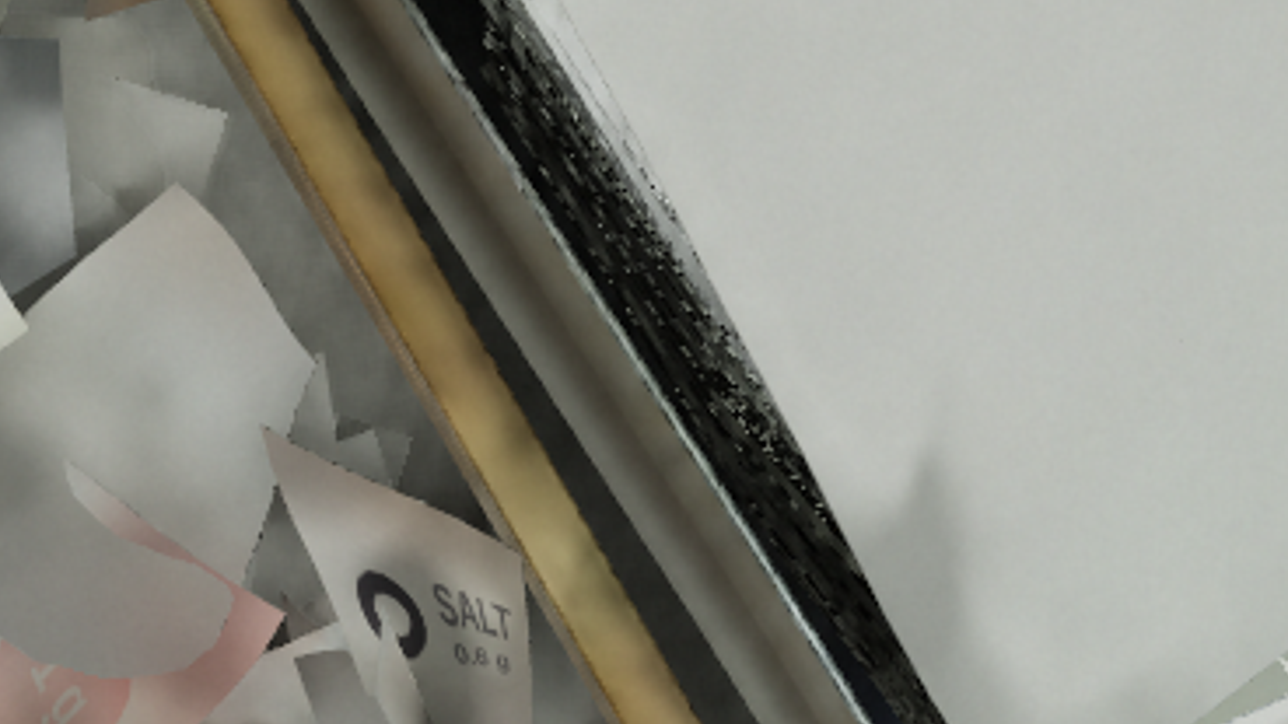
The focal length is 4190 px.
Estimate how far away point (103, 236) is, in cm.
48.8
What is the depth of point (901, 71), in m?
0.439
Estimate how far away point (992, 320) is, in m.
0.434
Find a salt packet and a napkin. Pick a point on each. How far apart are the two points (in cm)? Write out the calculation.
Salt packet: pixel (400, 536), depth ≈ 47.0 cm
Napkin: pixel (1079, 382), depth ≈ 43.5 cm
Difference in the image plane ≈ 7.7 cm
Depth difference = 47.0 - 43.5 = 3.5 cm
Distance = √(difference in the image plane² + depth difference²) = √(7.7² + 3.5²) = 8.5 cm
